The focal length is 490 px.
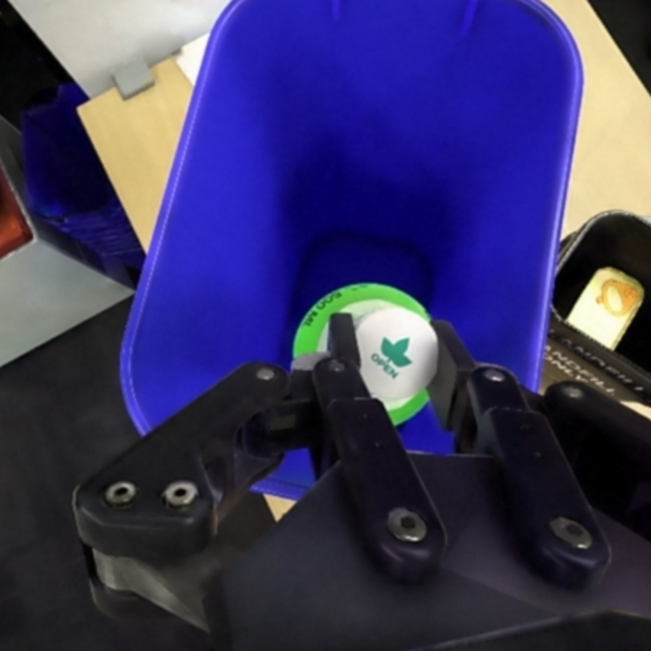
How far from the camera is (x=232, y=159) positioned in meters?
0.324

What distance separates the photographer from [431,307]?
0.523m

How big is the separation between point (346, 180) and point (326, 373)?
37.9cm

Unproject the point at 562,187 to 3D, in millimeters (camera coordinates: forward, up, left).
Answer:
(247, 67, -115)

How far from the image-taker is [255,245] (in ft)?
1.310

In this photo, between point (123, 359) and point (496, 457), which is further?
point (123, 359)

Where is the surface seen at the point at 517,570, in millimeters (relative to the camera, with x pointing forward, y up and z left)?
(75, -38, -30)

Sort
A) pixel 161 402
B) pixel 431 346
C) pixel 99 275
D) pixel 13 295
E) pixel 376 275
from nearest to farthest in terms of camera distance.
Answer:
1. pixel 431 346
2. pixel 161 402
3. pixel 376 275
4. pixel 13 295
5. pixel 99 275

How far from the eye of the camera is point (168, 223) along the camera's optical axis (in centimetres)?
25.5

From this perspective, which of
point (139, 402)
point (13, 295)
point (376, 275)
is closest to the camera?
point (139, 402)

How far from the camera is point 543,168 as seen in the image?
0.272 meters

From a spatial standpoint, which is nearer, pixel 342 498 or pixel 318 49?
pixel 342 498

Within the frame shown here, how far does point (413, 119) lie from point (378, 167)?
0.223 ft

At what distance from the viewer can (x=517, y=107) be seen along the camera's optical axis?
31.9 cm

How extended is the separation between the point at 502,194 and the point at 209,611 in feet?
1.090

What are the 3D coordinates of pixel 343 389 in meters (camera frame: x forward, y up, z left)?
(0.116, -0.015, -0.004)

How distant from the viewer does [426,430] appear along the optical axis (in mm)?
407

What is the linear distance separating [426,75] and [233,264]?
0.181m

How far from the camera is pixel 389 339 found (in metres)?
0.157

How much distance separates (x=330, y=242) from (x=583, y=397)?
0.465m

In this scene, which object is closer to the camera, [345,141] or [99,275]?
[345,141]

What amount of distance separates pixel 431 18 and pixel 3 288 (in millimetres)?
1077

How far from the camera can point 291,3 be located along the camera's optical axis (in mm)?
301
